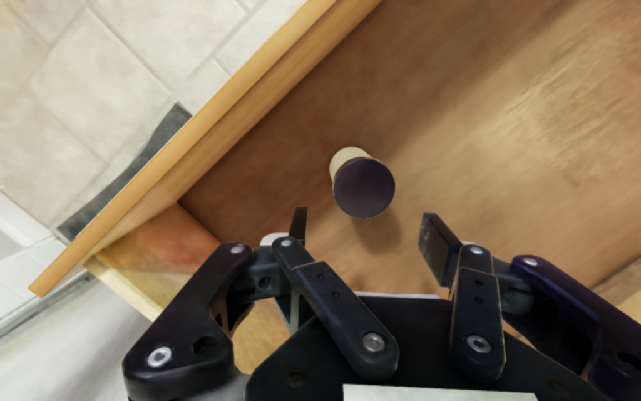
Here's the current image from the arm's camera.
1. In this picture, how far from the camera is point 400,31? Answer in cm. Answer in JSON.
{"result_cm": 26.7}
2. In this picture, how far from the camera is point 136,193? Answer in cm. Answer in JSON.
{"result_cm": 16.5}
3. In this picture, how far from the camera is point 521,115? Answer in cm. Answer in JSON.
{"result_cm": 28.9}
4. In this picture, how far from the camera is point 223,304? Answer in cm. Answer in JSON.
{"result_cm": 9.6}
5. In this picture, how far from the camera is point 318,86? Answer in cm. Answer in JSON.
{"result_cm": 27.8}
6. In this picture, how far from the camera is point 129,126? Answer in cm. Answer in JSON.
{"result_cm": 89.7}
